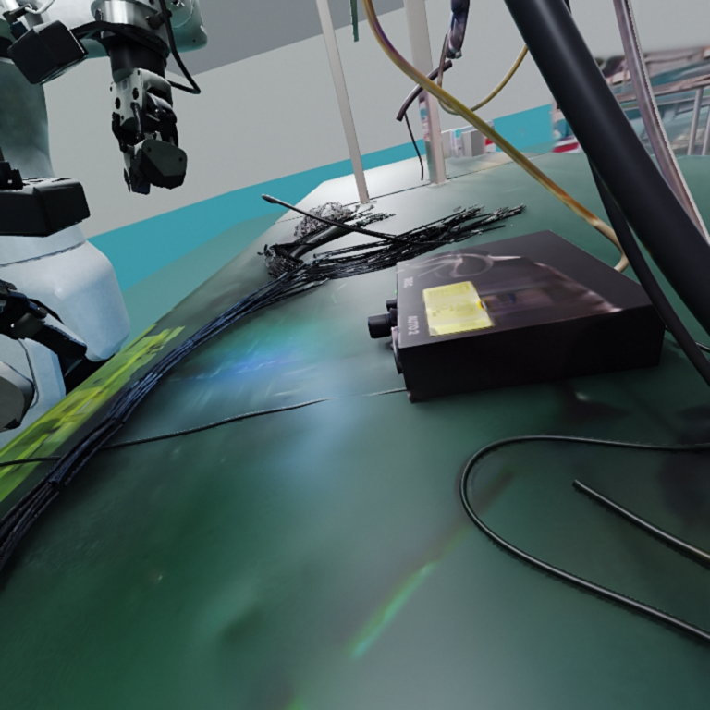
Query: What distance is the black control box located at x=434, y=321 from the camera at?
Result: 328 mm
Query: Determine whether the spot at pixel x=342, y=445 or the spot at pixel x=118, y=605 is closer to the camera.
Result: the spot at pixel x=118, y=605
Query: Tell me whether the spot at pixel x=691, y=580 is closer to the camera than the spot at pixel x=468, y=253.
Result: yes
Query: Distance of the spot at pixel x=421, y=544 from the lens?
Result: 215 mm
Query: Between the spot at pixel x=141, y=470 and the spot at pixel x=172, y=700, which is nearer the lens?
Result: the spot at pixel x=172, y=700
